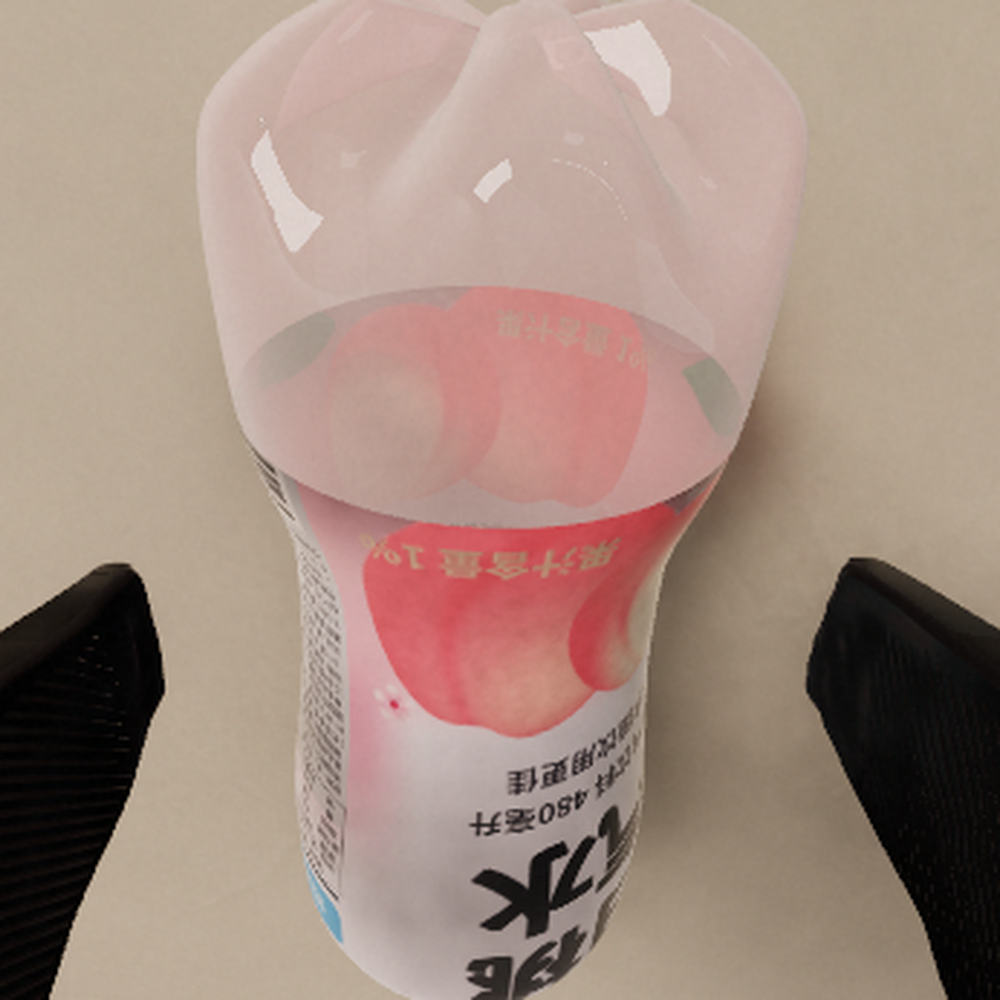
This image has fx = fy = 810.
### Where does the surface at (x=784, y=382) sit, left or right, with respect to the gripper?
Right

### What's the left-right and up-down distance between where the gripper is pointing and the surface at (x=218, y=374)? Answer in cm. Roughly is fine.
5 centimetres left and 2 centimetres up

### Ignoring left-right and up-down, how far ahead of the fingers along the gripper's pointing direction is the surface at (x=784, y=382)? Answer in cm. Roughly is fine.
About 5 centimetres

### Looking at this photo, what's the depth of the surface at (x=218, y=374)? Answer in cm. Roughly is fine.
About 15 centimetres

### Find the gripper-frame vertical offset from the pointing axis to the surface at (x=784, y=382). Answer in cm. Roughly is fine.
2 centimetres up

